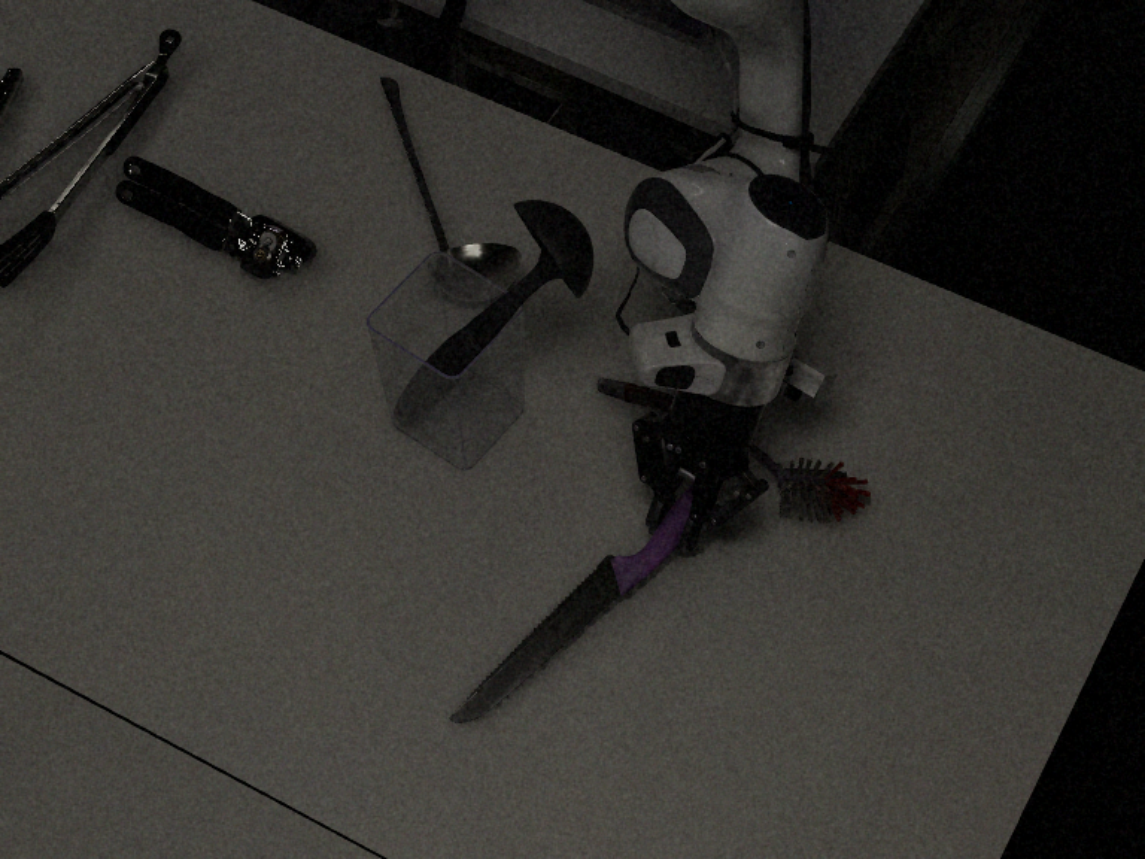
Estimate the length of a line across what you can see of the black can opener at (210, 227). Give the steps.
Physical size ~ 5.0 cm
Endpoints: (202, 244), (224, 200)
Size in pixels = sqrt((224 - 202)**2 + (244 - 200)**2) = 49 px
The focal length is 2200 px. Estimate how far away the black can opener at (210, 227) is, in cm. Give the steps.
Distance = focal length * physical size / size in pixels = 2200 * 5.0 / 49 = 224.5 cm
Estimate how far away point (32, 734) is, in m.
1.884
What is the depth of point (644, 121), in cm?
247.0
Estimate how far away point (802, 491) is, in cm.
198.4
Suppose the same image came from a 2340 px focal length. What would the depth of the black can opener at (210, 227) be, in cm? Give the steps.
Distance = focal length * physical size / size in pixels = 2340 * 5.0 / 49 = 238.8 cm
